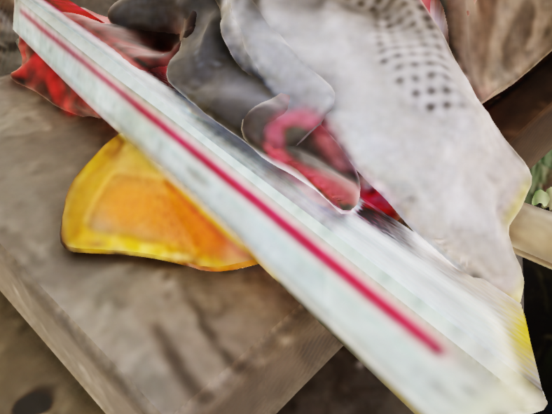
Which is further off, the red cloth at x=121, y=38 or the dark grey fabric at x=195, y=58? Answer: red cloth
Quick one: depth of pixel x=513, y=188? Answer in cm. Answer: 19.1
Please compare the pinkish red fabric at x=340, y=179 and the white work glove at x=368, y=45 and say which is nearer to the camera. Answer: pinkish red fabric
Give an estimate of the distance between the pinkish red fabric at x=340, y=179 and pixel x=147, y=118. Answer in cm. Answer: 8.2
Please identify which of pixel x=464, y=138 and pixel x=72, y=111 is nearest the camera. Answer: pixel x=464, y=138
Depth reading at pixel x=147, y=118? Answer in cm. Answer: 18.8
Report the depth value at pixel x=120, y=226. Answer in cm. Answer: 18.0
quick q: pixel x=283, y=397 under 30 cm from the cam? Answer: yes
